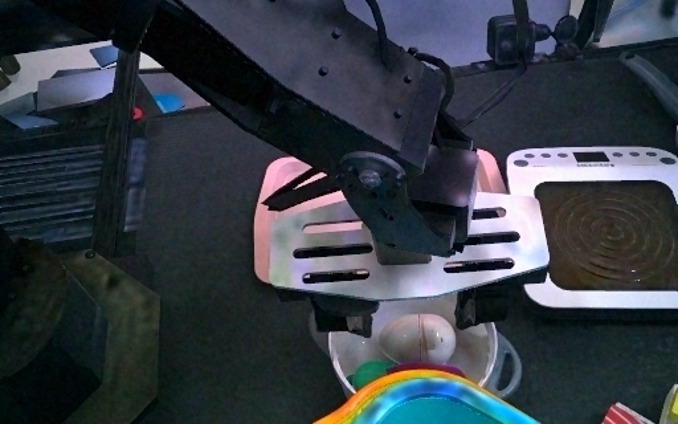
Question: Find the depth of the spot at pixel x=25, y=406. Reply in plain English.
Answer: From the lens, the spot at pixel x=25, y=406 is about 42.3 centimetres away.

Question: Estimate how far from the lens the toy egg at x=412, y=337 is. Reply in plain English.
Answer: Along the camera's viewing axis, the toy egg at x=412, y=337 is 48.7 centimetres out.

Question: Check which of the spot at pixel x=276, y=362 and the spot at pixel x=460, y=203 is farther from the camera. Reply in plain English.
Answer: Of the spot at pixel x=276, y=362 and the spot at pixel x=460, y=203, the more remote from the camera is the spot at pixel x=276, y=362.

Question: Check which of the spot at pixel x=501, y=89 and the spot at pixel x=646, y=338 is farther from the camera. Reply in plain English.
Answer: Comparing how far the spot at pixel x=501, y=89 and the spot at pixel x=646, y=338 are from the camera, the farther is the spot at pixel x=646, y=338.

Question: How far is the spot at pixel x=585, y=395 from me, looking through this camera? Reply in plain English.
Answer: The spot at pixel x=585, y=395 is at a depth of 48.9 centimetres.

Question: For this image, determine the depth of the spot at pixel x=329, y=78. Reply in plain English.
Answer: The camera is separated from the spot at pixel x=329, y=78 by 23.7 centimetres.

